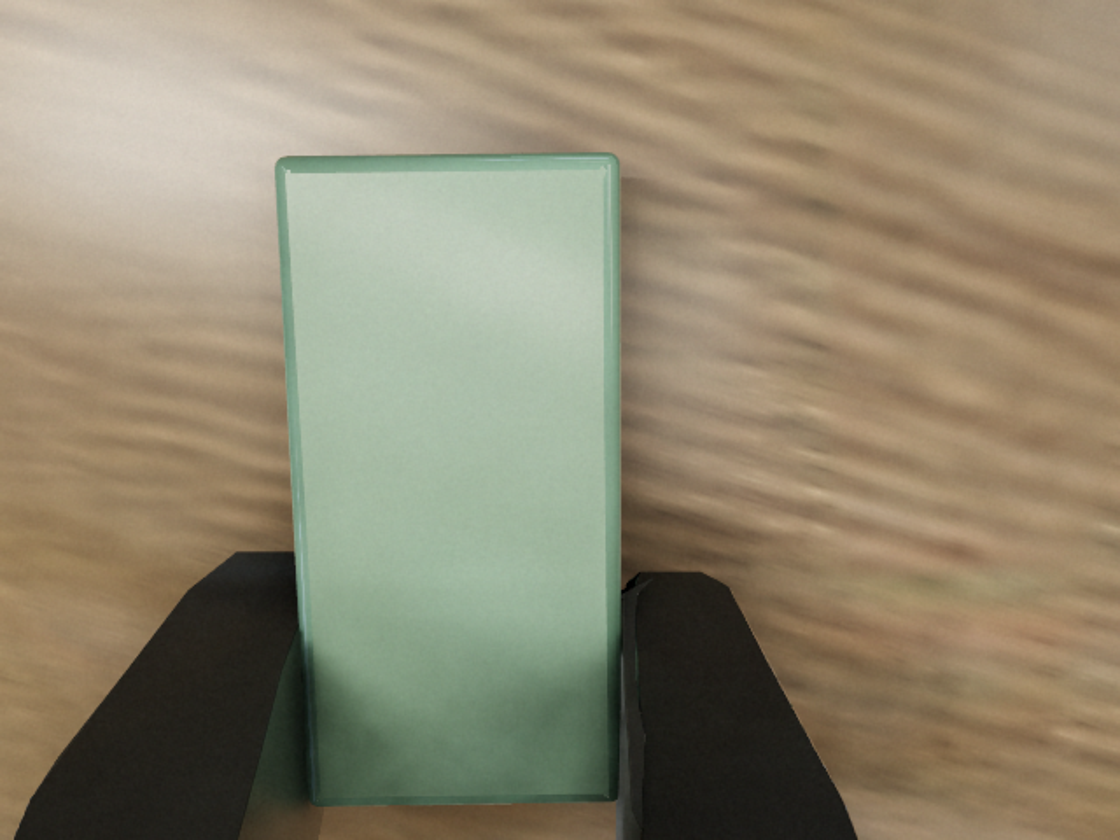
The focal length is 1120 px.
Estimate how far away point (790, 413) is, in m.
0.134
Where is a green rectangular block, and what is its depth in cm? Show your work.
Position in the image: (406, 270)
Opposite edges: (447, 154), (455, 804)
Apparent span = √((455 - 447)² + (804 - 154)²) = 650 px
True span ≈ 6.0 cm
Distance = focal length · true span / apparent span = 1120 · 6.0 / 650 = 10.3 cm
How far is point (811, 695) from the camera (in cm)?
14.1
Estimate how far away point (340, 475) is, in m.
0.100
